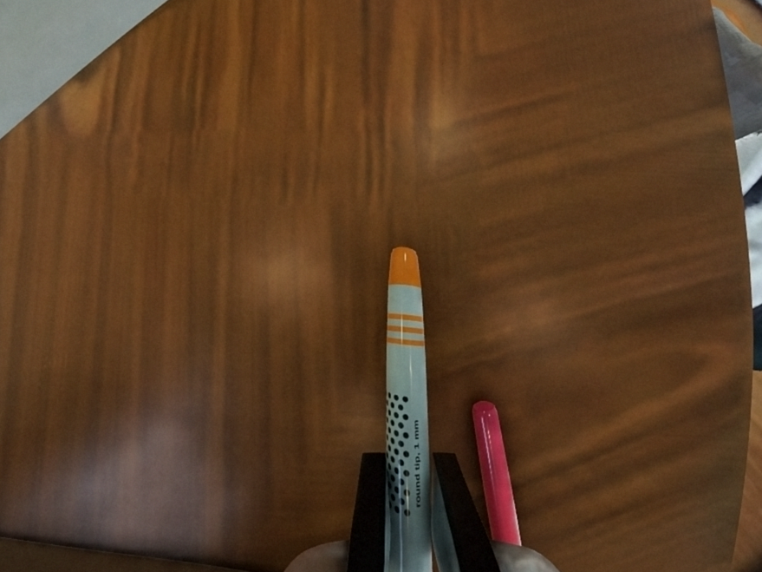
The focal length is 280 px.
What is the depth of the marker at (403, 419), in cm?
7.5
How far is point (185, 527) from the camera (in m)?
0.108
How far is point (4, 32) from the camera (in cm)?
38.4
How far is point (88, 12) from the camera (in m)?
0.393
